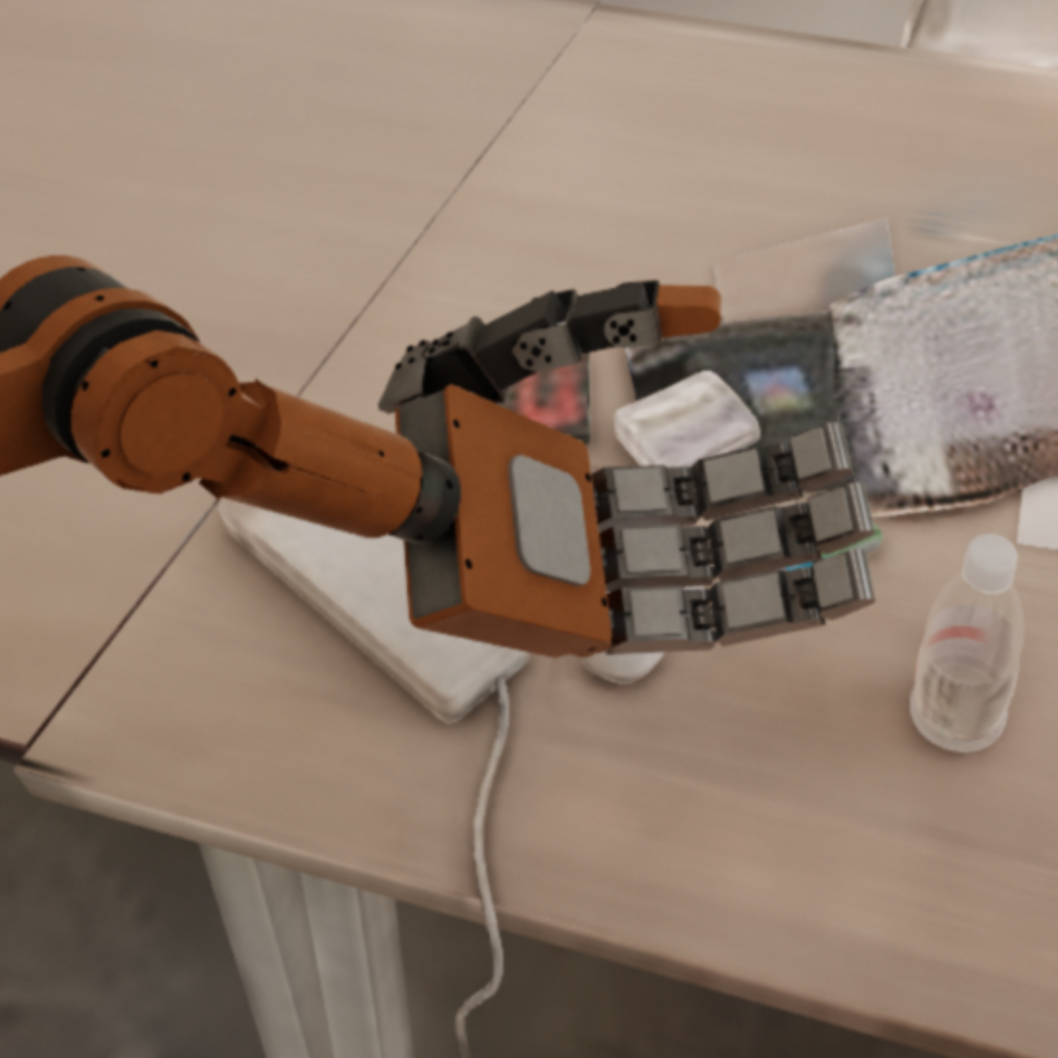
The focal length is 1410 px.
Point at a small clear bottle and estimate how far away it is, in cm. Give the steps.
Location: (951, 653)
Endpoints: (920, 650), (1017, 672)
Size in the image = √((1017 - 920)² + (672 - 650)²) = 99 px
True size ≈ 6.0 cm
Distance from the camera = focal length × true size / size in the image = 1410 × 6.0 / 99 = 85.5 cm
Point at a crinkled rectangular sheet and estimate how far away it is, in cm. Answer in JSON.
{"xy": [947, 338], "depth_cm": 114.2}
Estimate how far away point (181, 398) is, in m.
0.548
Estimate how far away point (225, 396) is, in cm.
56.5
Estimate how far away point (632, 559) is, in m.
0.802
